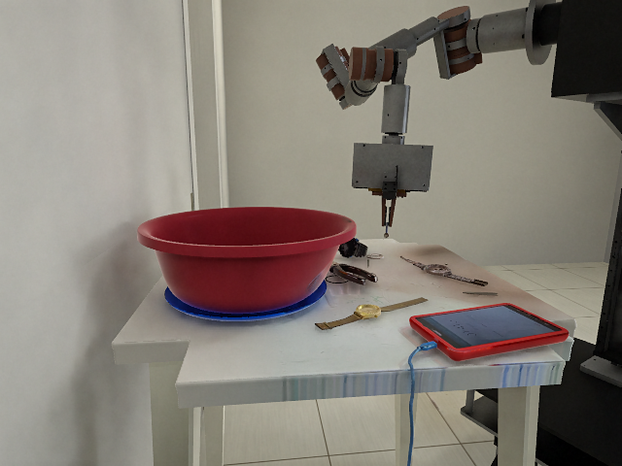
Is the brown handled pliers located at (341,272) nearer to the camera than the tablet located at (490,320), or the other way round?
the tablet
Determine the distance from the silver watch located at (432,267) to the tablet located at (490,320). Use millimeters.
~290 millimetres
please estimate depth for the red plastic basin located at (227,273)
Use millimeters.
~545 millimetres
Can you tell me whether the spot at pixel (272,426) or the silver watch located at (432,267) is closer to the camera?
the silver watch located at (432,267)
